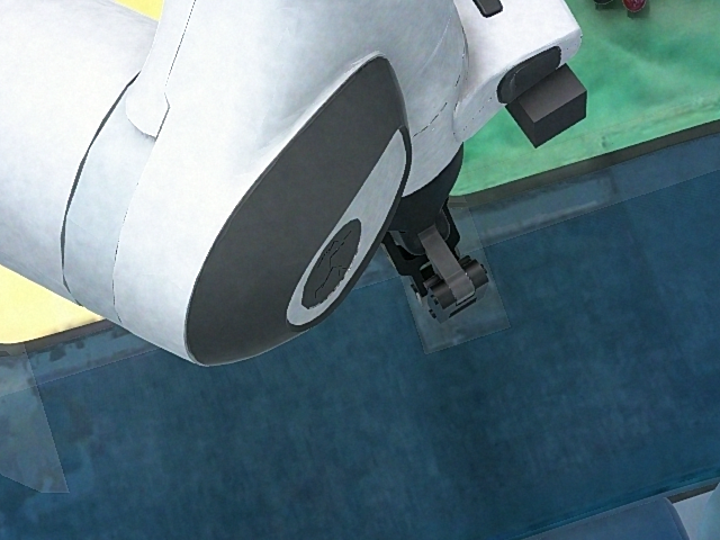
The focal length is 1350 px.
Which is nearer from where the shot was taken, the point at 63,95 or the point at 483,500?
the point at 63,95

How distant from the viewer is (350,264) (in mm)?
439

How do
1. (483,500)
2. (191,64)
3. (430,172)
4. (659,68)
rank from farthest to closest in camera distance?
(659,68) > (483,500) > (430,172) > (191,64)

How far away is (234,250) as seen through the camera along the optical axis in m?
0.389

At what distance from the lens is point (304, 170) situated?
1.296ft

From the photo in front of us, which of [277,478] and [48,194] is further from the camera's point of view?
[277,478]

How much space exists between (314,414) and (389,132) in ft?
1.359

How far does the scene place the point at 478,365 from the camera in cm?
81.1

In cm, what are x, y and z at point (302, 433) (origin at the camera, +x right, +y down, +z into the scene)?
(-3.4, 9.7, 80.2)

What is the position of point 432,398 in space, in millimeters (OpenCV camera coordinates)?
(43, 77, 805)

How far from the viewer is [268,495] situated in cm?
78.9

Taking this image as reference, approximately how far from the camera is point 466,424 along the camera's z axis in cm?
79.7

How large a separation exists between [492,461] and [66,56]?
1.479 feet

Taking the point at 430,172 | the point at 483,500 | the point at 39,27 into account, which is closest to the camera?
the point at 39,27

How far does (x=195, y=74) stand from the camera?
0.386 metres

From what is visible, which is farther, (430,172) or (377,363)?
(377,363)

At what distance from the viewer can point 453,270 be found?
1.946ft

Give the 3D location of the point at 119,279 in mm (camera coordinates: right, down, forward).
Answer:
(-71, 3, 401)

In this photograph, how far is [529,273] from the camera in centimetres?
83.1

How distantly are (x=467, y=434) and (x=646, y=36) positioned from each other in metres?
0.292

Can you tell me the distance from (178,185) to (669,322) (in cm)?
49.2

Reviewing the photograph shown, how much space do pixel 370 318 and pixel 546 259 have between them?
11.5 centimetres

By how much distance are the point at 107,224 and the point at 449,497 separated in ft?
1.414
